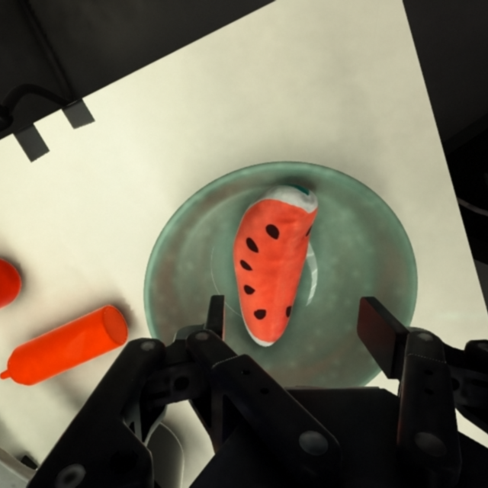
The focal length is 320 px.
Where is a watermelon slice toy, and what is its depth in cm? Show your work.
Position in the image: (268, 261)
Edges: (233, 253), (301, 271)
Size in pixels = √((301 - 233)² + (271 - 253)²) = 70 px
Real size ≈ 5.1 cm
Distance from the camera = focal length · real size / size in pixels = 320 · 5.1 / 70 = 23.3 cm
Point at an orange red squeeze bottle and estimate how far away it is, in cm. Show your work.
Position in the image: (94, 333)
Edges: (0, 377), (124, 320)
Size in pixels = √((124 - 0)² + (377 - 320)²) = 136 px
Real size ≈ 11.6 cm
Distance from the camera = focal length · real size / size in pixels = 320 · 11.6 / 136 = 27.3 cm
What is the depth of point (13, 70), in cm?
91.8
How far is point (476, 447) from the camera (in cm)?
7.7
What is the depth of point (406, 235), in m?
0.189
